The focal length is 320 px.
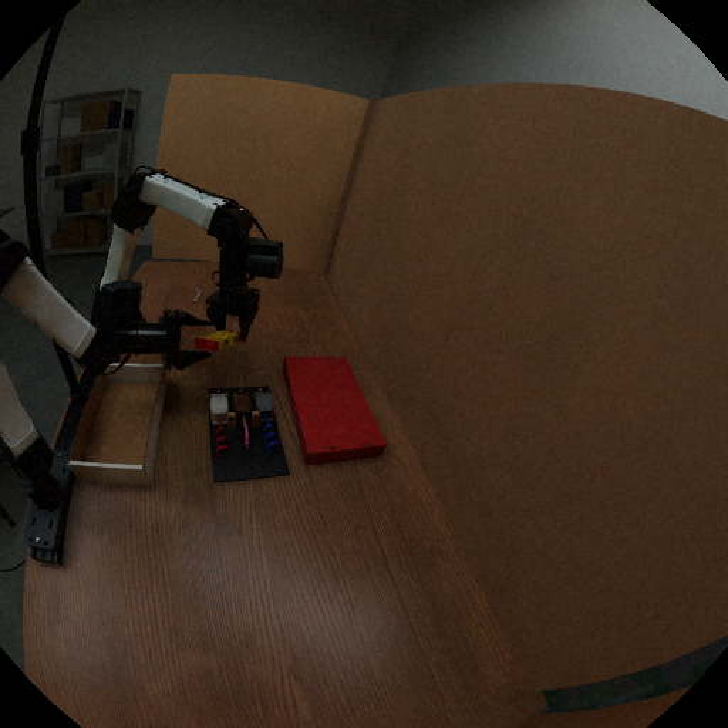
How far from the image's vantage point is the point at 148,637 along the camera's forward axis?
10.19 inches

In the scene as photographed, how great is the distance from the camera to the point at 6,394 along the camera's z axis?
8.41 inches

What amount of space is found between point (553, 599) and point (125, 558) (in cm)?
67.7

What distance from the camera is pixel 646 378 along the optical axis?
0.264 m

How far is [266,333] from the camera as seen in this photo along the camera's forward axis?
922 millimetres

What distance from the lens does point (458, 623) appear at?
0.405 meters

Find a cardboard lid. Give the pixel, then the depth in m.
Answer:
[326,390], 0.736 m

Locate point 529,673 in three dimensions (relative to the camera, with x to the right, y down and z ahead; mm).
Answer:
(297, 554, 316)

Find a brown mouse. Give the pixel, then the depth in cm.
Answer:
(243, 400), 63.6 cm

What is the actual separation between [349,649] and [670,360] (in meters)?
0.578

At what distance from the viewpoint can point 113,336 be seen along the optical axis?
1.298ft

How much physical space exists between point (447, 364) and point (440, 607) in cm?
46.7

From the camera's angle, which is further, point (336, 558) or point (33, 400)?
point (33, 400)

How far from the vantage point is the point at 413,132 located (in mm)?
708

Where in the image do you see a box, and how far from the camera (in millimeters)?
[97,451], 455 millimeters

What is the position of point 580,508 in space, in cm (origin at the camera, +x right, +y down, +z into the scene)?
(29.5, 19.6, 33.0)

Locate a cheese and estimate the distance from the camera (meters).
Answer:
[219,337], 0.565 meters

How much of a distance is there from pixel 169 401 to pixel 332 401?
14.81 inches

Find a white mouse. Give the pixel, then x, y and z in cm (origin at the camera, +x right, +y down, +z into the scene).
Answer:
(216, 408), at (-30.1, 9.2, 59.7)

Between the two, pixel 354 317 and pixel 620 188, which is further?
pixel 354 317

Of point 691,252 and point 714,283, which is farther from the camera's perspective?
point 691,252

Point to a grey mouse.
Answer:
(266, 400)

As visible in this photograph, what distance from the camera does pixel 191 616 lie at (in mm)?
315
